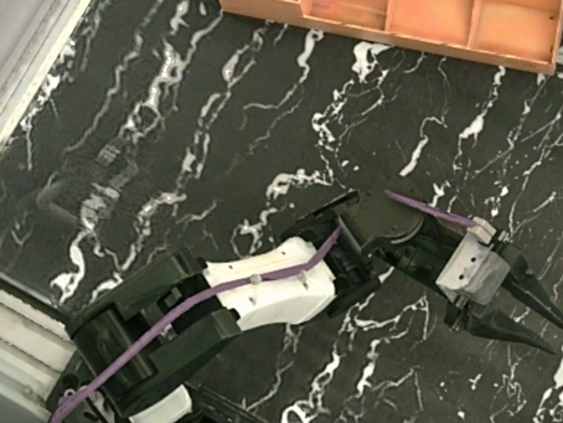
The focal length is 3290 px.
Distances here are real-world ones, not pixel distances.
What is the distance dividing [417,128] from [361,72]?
78mm

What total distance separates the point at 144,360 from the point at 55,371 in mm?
449

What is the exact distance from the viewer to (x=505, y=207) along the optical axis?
3152 millimetres

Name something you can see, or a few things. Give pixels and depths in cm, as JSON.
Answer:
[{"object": "orange divided organizer box", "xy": [517, 32], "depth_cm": 318.0}]

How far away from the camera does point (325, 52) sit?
3.196m

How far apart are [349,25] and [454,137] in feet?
0.486

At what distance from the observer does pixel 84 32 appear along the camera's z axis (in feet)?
10.567

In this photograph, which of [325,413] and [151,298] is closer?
[151,298]

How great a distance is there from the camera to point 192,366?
2.738 metres

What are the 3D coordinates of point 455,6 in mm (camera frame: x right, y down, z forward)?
(168, -197, 3165)

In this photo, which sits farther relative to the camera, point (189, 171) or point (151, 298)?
point (189, 171)

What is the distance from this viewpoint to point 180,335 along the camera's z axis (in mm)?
2726

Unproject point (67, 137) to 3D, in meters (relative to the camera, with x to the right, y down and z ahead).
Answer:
(-0.208, -0.072, 3.202)

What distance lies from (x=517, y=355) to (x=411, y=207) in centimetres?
32.3

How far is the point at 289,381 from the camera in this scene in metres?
3.138

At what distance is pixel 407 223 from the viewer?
9.354 feet

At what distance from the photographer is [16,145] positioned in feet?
10.515
